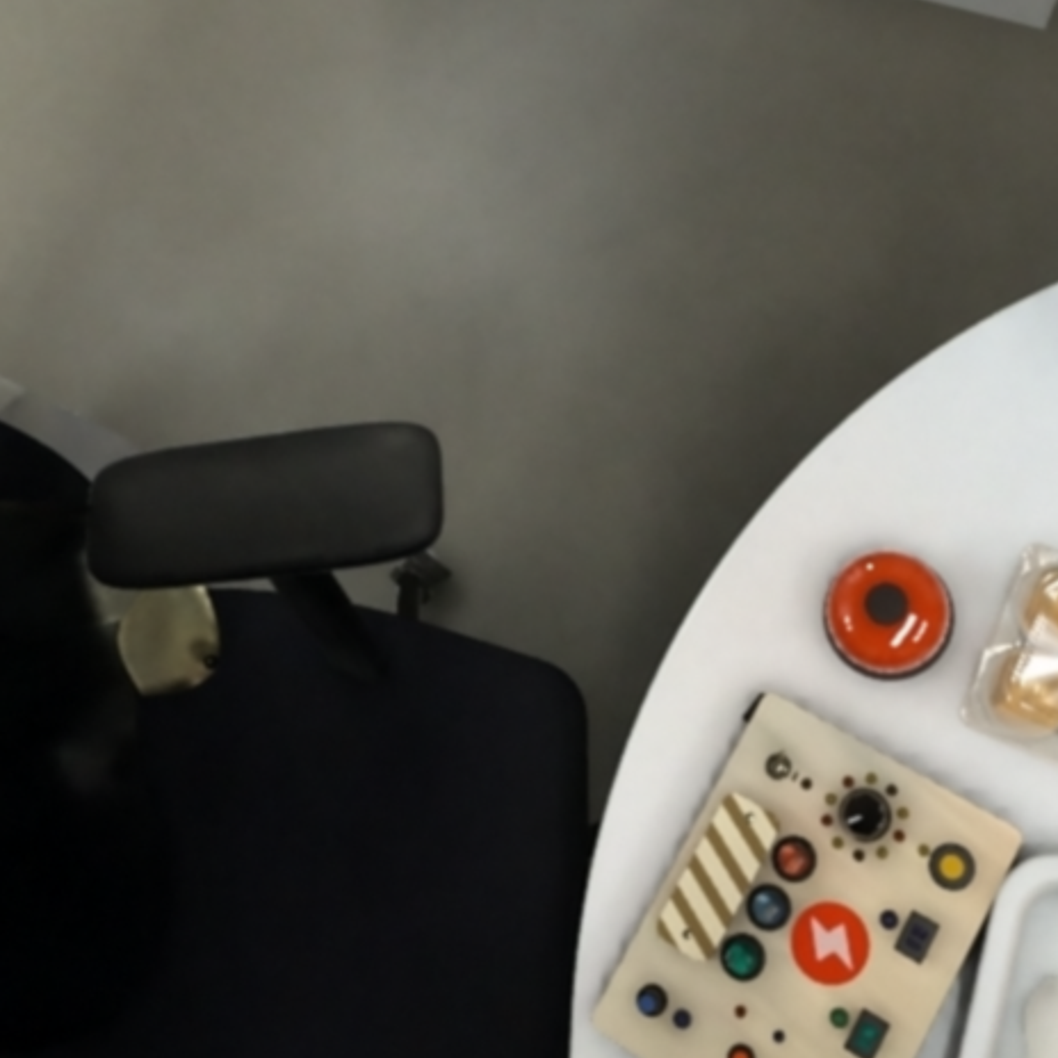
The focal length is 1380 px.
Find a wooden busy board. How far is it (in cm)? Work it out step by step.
Position in the image: (771, 995)
Endpoints: (668, 873), (939, 1008)
Size in the image = √((939 - 668)² + (1008 - 873)²) = 303 px
Physical size ≈ 14.9 cm
Distance from the camera = focal length × physical size / size in the image = 1380 × 14.9 / 303 = 67.9 cm
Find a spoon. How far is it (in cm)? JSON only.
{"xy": [1052, 1027], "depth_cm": 68.7}
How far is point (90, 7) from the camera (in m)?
1.93
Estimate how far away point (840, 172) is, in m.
1.64
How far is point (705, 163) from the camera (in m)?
1.68
